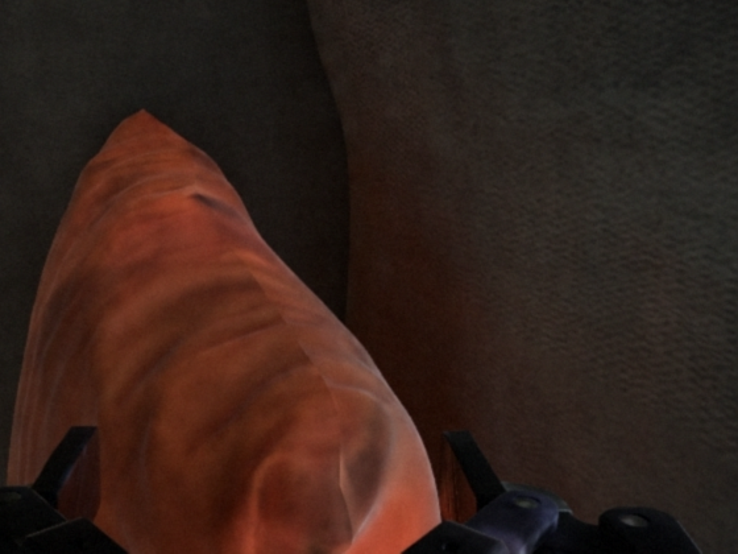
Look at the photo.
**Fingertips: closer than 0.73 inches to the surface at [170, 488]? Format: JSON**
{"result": false}

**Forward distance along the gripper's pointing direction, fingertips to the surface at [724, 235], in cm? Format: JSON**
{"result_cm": 1.2}

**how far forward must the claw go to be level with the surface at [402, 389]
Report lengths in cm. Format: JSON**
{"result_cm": 19.5}

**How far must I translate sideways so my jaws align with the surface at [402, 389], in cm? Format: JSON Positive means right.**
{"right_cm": 6.5}

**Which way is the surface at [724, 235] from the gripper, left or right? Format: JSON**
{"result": "right"}

